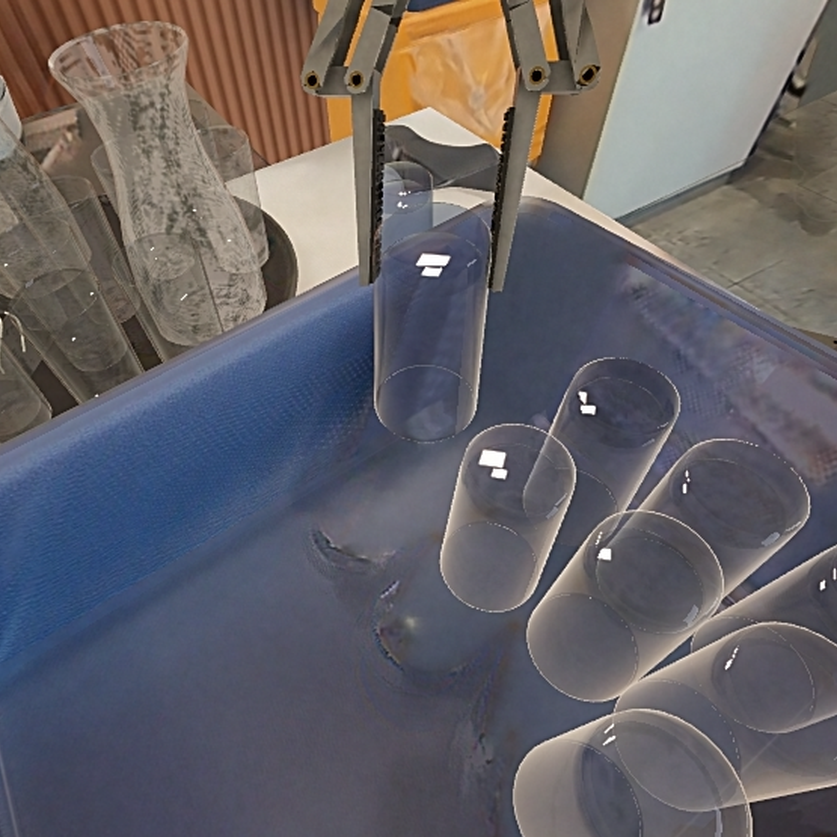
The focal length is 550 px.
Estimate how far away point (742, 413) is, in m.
0.31
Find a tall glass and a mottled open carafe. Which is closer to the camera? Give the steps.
Tall glass: at (189, 323), depth ≈ 40.7 cm
Mottled open carafe: at (131, 125), depth ≈ 35.9 cm
Depths: 35.9 < 40.7
Closer: mottled open carafe
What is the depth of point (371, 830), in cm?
28.7
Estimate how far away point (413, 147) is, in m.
0.64
